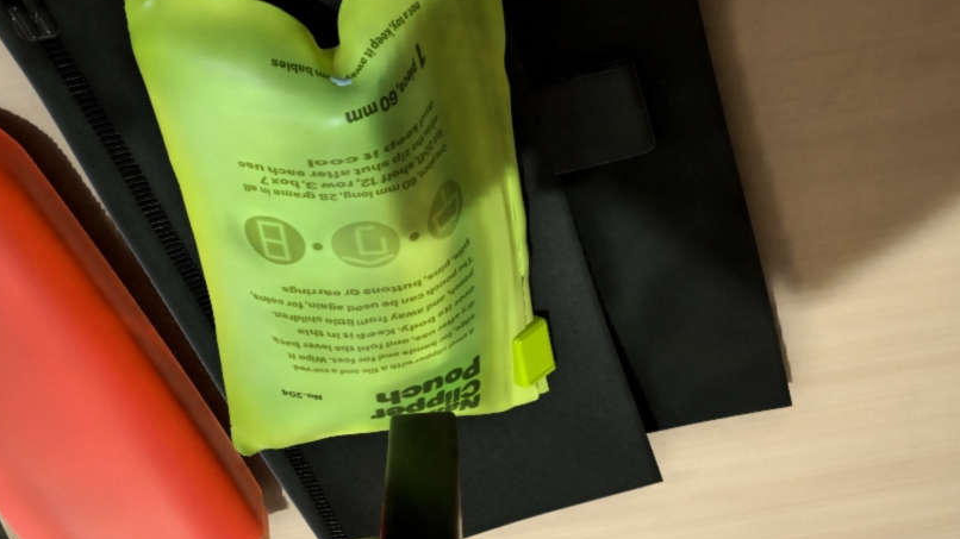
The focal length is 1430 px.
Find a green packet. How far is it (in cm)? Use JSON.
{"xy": [360, 208], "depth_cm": 21.8}
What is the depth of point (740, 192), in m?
0.258
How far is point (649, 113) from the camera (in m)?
0.246
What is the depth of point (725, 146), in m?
0.251
